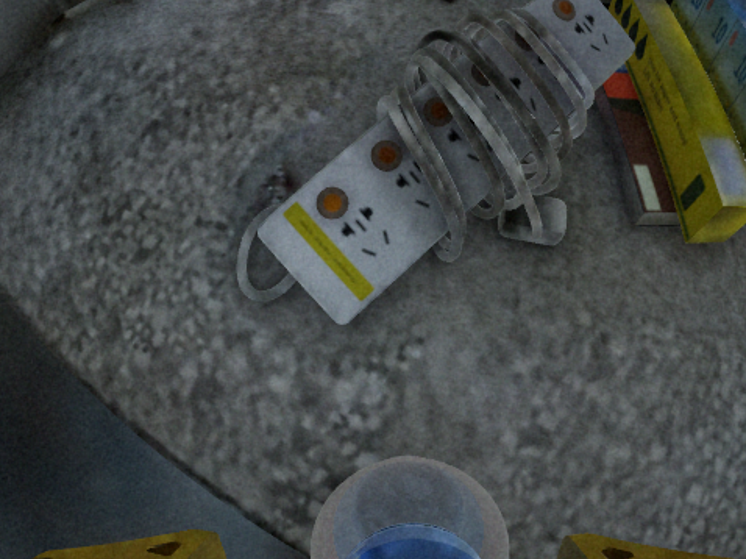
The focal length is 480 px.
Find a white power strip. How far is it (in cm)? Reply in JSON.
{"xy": [422, 139], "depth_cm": 27.7}
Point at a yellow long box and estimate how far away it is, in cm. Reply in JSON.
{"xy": [714, 150], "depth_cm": 28.1}
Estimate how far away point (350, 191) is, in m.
0.286
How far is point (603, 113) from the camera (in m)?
0.387
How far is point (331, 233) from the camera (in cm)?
28.4
